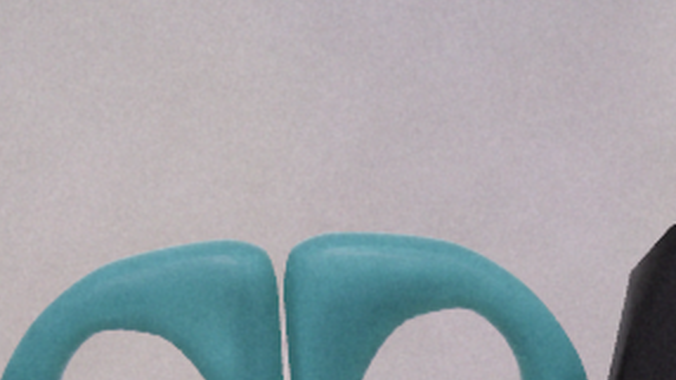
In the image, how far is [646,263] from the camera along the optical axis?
0.411 feet

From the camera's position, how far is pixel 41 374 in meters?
0.129

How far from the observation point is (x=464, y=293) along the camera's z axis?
0.129m

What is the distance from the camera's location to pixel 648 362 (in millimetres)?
113

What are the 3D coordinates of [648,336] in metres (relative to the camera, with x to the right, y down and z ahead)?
(0.025, 0.012, 0.115)

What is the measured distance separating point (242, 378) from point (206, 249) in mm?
12

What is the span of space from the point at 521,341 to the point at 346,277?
1.7 cm

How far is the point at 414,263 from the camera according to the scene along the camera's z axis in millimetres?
129

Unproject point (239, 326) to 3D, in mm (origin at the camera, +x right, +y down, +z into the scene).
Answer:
(-9, 12, 129)

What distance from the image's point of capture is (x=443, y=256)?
0.424 feet

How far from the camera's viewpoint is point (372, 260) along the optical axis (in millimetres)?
129

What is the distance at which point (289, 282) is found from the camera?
0.130 m

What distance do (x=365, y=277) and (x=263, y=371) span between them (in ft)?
0.042
